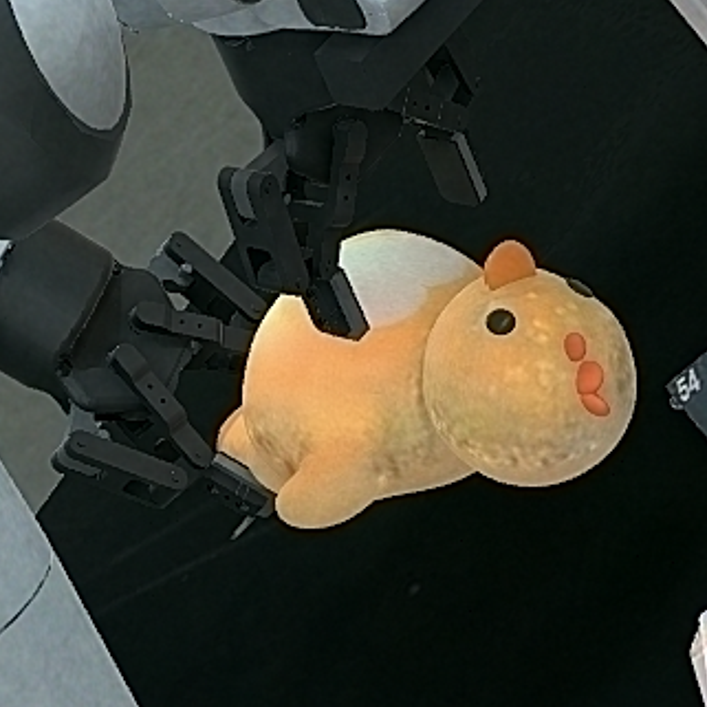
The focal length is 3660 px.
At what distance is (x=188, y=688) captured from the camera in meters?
1.86

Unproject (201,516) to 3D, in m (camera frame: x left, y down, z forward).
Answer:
(0.082, 0.088, 1.965)

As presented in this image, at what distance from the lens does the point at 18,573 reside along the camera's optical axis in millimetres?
967

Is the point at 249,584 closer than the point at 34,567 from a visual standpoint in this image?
No

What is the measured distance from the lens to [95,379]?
5.555 ft

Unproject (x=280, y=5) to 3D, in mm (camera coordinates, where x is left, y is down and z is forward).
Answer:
(29, -139, 1468)

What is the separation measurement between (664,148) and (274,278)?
0.43 meters

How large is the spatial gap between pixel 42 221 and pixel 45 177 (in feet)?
0.09

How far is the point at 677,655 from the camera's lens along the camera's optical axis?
1.64m

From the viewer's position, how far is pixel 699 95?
1932 millimetres

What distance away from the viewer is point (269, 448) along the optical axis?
5.487 ft

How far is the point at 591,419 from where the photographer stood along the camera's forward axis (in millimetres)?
1592

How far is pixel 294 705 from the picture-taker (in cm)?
179.6

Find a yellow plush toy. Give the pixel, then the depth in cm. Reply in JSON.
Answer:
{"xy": [452, 408], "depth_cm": 160.0}

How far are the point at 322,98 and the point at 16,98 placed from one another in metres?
0.56

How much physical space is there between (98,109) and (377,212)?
107.4 cm
